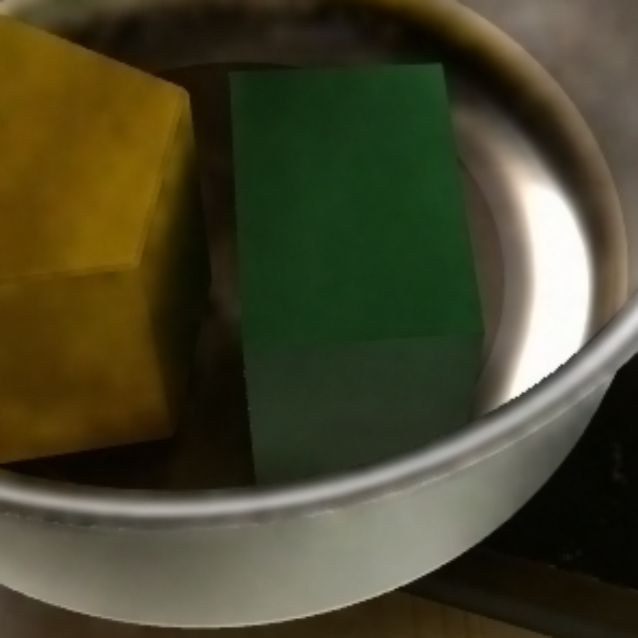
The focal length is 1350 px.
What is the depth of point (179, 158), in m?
0.156
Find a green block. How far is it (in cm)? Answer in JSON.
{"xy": [365, 216], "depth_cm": 15.5}
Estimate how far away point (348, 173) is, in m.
0.158
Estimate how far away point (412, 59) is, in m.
0.217
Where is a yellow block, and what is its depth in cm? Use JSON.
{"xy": [87, 285], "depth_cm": 14.3}
